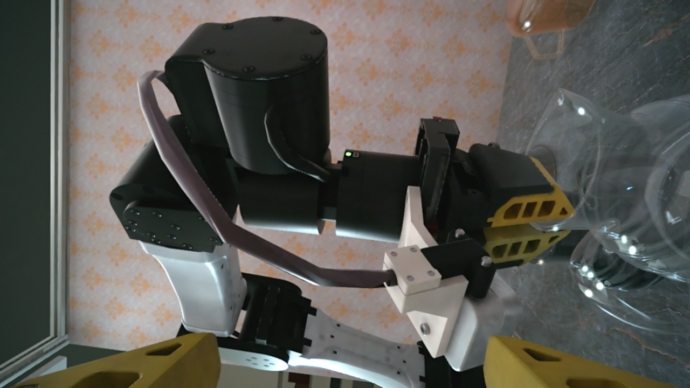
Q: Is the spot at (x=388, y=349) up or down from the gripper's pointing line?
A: down
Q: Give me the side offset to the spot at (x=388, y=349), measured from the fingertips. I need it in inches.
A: right 1.9in
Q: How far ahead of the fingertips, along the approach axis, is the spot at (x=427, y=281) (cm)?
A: 3.9cm
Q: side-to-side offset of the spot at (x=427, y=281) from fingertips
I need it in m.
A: right 0.028m
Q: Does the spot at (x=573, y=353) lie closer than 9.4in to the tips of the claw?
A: no
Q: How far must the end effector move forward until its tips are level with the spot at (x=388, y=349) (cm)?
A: 29.0cm
